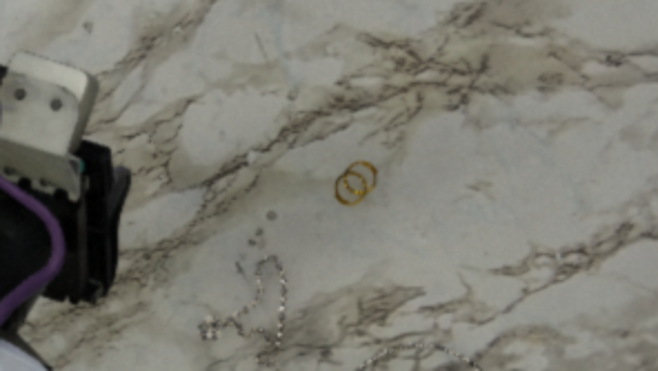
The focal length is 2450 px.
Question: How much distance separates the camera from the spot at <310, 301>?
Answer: approx. 1.41 m

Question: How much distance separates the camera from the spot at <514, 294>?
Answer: approx. 1.38 m

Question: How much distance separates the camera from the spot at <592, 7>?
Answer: approx. 1.39 m

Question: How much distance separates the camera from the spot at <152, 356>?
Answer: approx. 1.43 m

